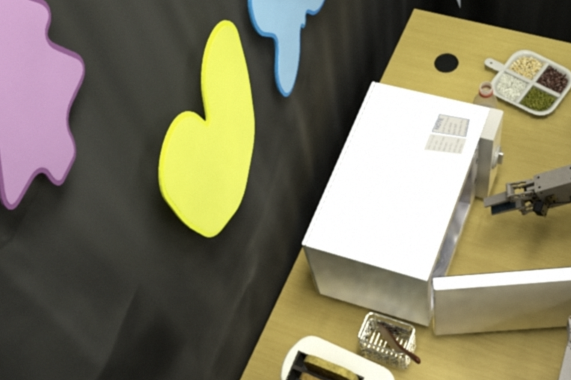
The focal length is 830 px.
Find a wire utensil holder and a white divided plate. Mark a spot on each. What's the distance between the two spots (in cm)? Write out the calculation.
Wire utensil holder: pixel (400, 365), depth ≈ 174.5 cm
White divided plate: pixel (500, 67), depth ≈ 203.3 cm
Difference in the image plane ≈ 75.6 cm
Depth difference = 203.3 - 174.5 = 28.8 cm
Straight-line distance = √(difference in the image plane² + depth difference²) = √(75.6² + 28.8²) = 80.9 cm
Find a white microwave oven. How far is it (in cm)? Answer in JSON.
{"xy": [385, 185], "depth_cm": 167.3}
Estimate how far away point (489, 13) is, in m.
2.666
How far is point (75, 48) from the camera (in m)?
1.039
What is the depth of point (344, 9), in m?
2.004
